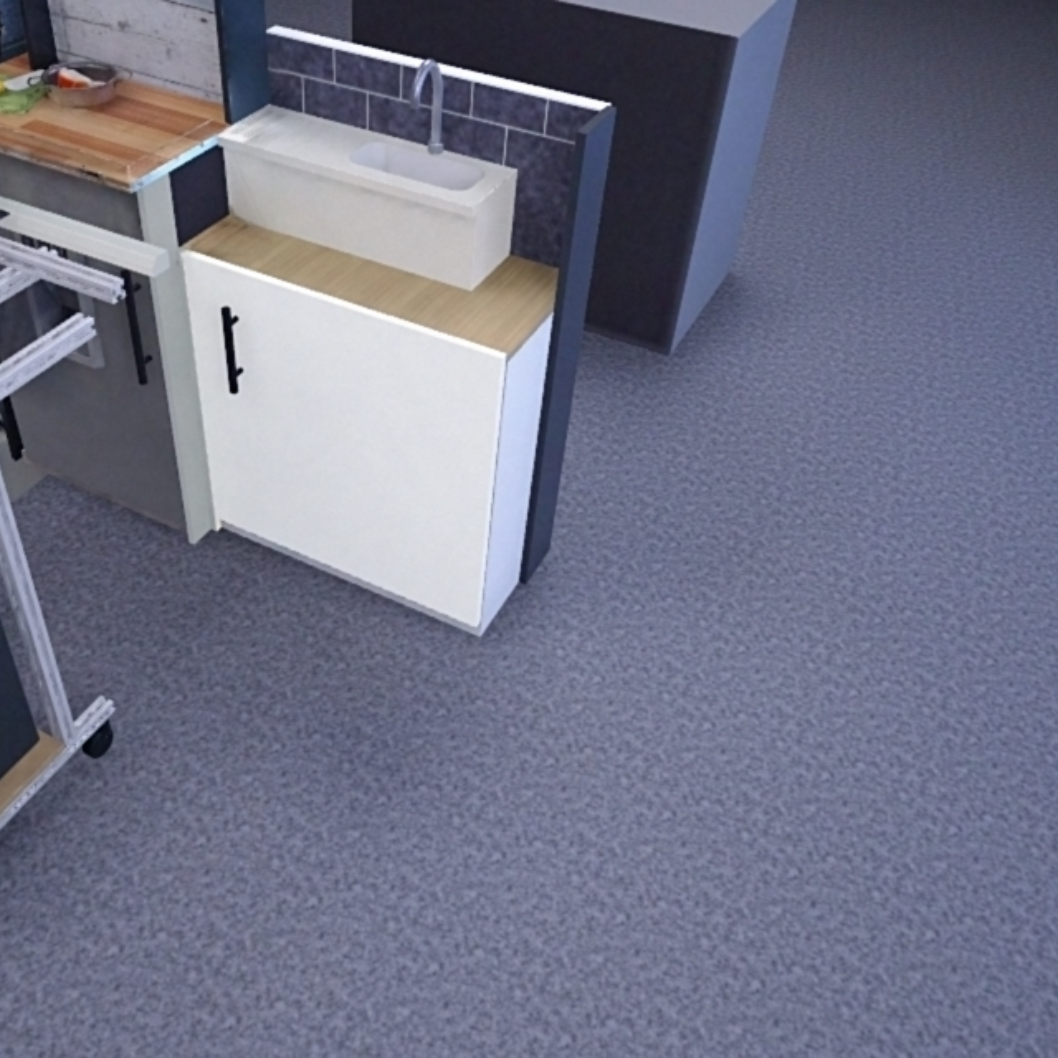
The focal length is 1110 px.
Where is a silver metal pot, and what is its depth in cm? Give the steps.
Position in the image: (58, 95)
Opposite edges: (29, 85), (115, 85)
Size in pixels = 115 - 29 = 86 px
Actual size ≈ 10.8 cm
Distance = focal length * actual size / size in pixels = 1110 * 10.8 / 86 = 139.4 cm
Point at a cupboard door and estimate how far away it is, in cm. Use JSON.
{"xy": [387, 432], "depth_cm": 142.6}
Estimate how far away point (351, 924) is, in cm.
126.5
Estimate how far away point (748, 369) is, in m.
2.133
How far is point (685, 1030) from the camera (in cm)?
118.8
